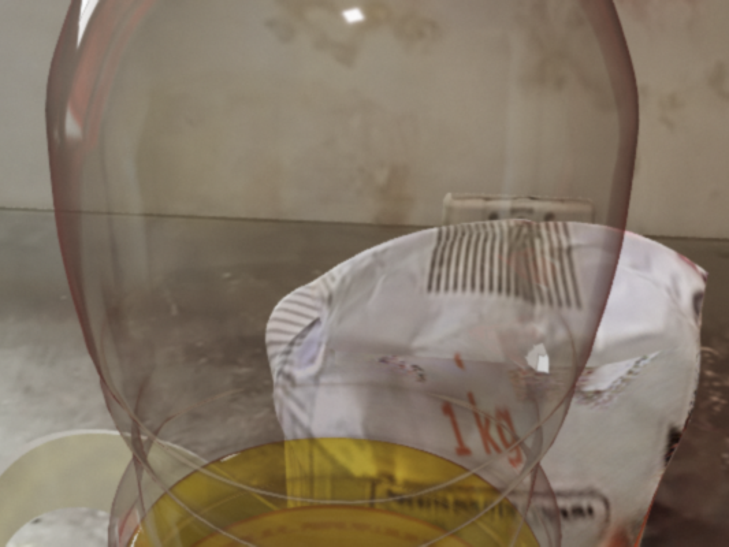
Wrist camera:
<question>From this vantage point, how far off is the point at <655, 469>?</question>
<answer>Roughly 31.1 centimeters.</answer>
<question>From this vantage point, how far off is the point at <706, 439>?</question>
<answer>Roughly 41.0 centimeters.</answer>
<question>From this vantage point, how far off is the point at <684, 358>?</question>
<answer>Roughly 29.0 centimeters.</answer>
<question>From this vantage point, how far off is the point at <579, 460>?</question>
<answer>Roughly 30.2 centimeters.</answer>
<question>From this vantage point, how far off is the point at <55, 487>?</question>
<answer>Roughly 17.1 centimeters.</answer>
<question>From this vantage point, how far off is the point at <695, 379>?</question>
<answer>Roughly 29.5 centimeters.</answer>
